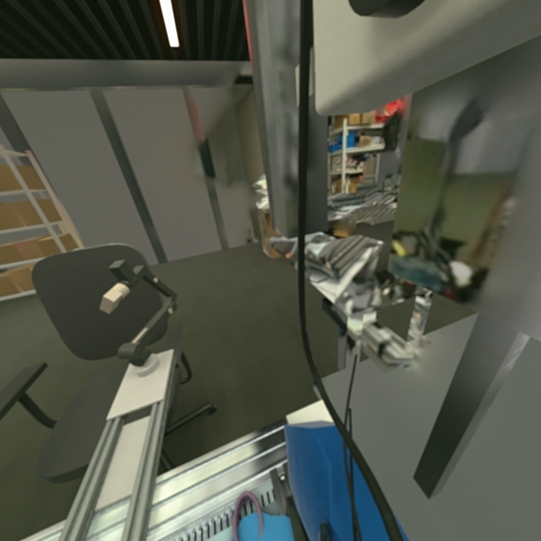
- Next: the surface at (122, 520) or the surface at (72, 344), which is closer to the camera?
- The surface at (122, 520) is nearer the lens.
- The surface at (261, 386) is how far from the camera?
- Looks like 1361 millimeters.
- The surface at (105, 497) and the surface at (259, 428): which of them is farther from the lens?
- Farther: the surface at (259, 428)
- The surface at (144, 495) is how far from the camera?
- The surface at (144, 495) sits about 374 millimeters away.
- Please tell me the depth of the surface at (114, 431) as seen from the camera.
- Roughly 481 millimeters.
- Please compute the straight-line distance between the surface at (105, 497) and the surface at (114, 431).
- About 118 millimeters apart.
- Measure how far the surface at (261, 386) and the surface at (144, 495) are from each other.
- Straight line: 1071 millimeters.
